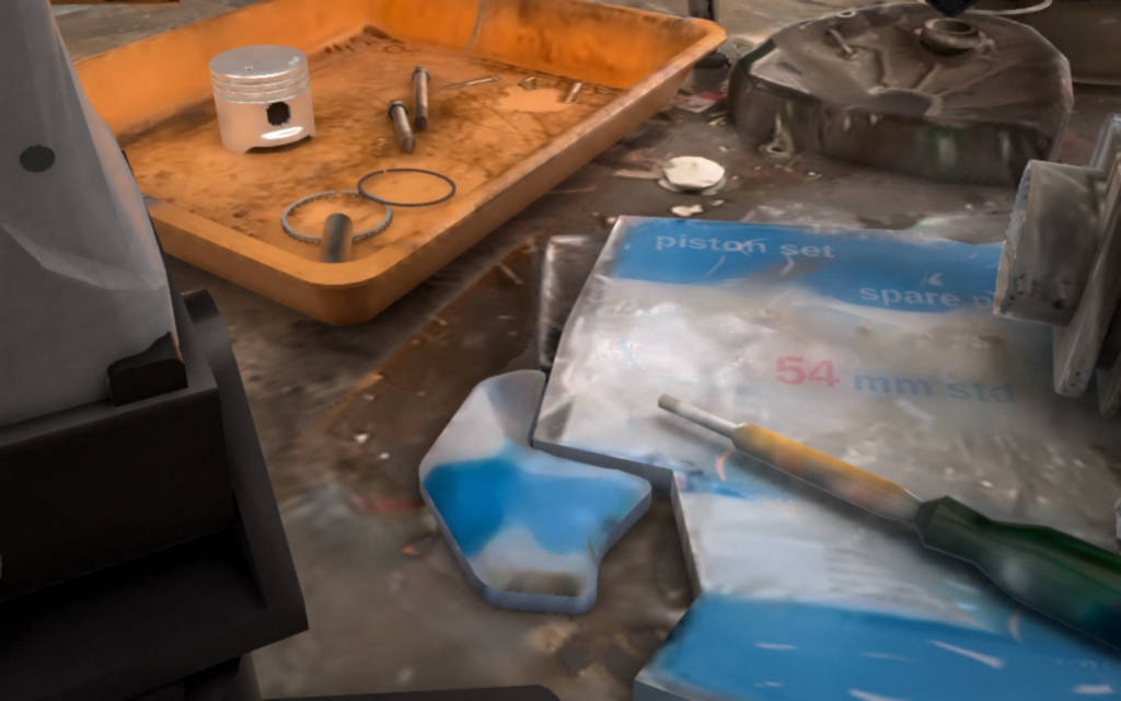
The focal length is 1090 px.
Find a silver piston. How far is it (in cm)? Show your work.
Position in the image: (263, 100)
Edge pixels: (215, 104), (309, 88)
Size in pixels = √((309 - 215)² + (104 - 88)²) = 95 px
Real size ≈ 5.3 cm
Distance from the camera = focal length · real size / size in pixels = 1090 · 5.3 / 95 = 60.8 cm
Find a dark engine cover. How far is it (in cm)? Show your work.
Position in the image: (875, 112)
Edge pixels: (735, 58), (1070, 116)
Size in pixels = √((1070 - 735)² + (116 - 58)²) = 340 px
Real size ≈ 19.5 cm
Distance from the camera = focal length · real size / size in pixels = 1090 · 19.5 / 340 = 62.5 cm
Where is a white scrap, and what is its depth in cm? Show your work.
Position in the image: (688, 176)
Edge pixels: (663, 173), (723, 173)
Size in pixels = 723 - 663 = 60 px
Real size ≈ 3.3 cm
Distance from the camera = focal length · real size / size in pixels = 1090 · 3.3 / 60 = 60.0 cm
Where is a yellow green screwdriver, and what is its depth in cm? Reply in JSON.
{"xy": [1036, 551], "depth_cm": 32.4}
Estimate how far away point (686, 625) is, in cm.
32.6
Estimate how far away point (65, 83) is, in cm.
13.8
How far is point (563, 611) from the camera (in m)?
0.34
